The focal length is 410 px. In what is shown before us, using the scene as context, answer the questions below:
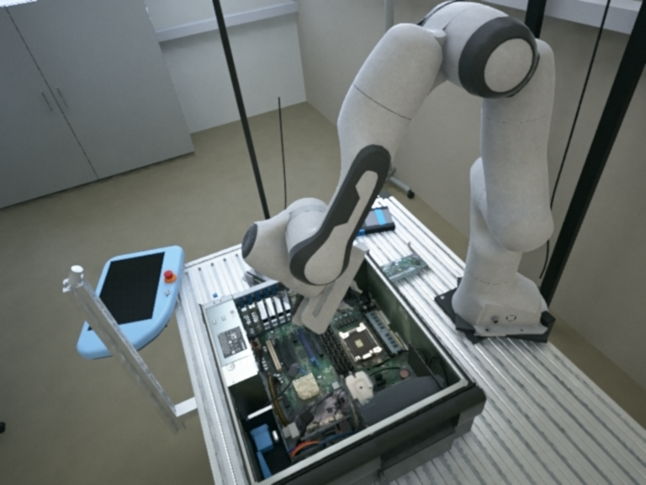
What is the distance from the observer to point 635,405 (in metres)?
1.640

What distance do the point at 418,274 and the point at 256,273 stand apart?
475mm

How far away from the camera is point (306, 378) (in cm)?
91.7

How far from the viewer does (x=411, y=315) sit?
0.857 m

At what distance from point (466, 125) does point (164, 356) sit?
1.921 m

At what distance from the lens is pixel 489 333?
3.189 ft

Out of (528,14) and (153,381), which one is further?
(528,14)

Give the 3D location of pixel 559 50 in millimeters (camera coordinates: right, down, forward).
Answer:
(870, -703, 1512)

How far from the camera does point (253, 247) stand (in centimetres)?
72.8

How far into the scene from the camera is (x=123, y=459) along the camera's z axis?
1.682 metres

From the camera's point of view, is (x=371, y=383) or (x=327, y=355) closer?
(x=371, y=383)

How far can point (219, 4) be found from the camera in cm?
109.1

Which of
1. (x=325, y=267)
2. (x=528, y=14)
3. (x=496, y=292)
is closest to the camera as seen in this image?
(x=325, y=267)

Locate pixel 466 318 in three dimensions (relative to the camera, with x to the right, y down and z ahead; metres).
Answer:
(0.350, 0.186, 1.005)

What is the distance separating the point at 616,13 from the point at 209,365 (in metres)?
1.521

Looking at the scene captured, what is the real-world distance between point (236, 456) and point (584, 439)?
27.26 inches

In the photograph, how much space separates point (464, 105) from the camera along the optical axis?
6.824 ft
